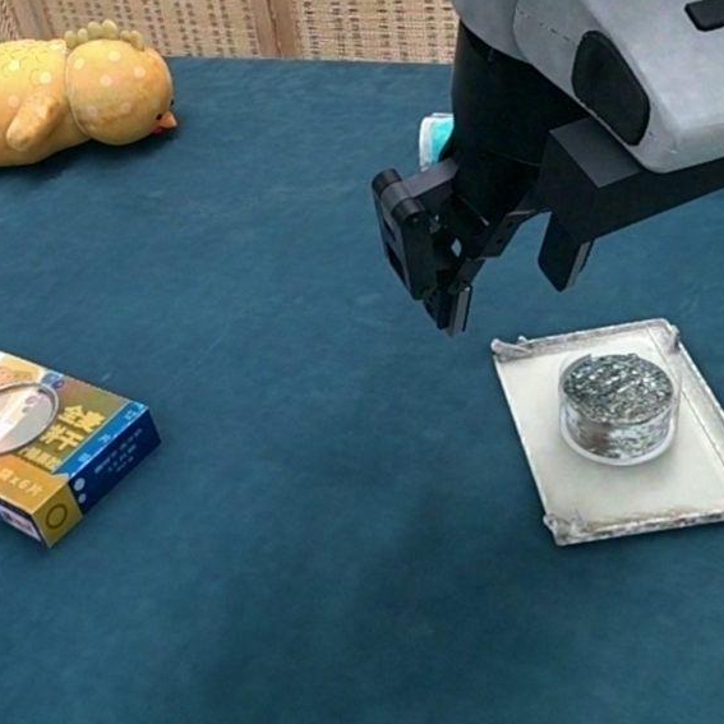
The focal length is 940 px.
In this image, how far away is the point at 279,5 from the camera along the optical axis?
1218 millimetres

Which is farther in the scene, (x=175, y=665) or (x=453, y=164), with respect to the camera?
(x=175, y=665)

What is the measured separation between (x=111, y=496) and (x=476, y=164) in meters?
0.281

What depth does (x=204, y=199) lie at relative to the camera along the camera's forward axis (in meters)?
0.751

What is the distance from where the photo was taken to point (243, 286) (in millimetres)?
647

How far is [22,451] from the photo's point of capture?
50.5 cm

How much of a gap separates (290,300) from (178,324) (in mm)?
77

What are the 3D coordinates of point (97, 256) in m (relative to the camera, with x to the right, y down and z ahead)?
(-0.201, -0.081, 0.709)

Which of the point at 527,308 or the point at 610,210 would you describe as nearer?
the point at 610,210

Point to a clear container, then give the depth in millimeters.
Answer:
(659, 433), 456 millimeters

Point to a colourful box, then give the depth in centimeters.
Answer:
(30, 482), 48.5 centimeters

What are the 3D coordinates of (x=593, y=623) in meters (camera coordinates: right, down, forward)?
(0.099, 0.112, 0.410)

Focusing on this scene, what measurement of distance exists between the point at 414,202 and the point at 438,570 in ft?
0.593

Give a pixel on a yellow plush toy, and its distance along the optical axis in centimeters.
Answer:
(101, 81), 78.4 centimeters

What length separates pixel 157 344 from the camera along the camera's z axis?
2.003ft

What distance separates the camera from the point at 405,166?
2.436 feet

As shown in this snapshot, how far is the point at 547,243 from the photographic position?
454mm

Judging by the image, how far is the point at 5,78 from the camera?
0.795m

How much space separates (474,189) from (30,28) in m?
1.344

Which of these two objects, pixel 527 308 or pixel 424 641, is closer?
pixel 424 641
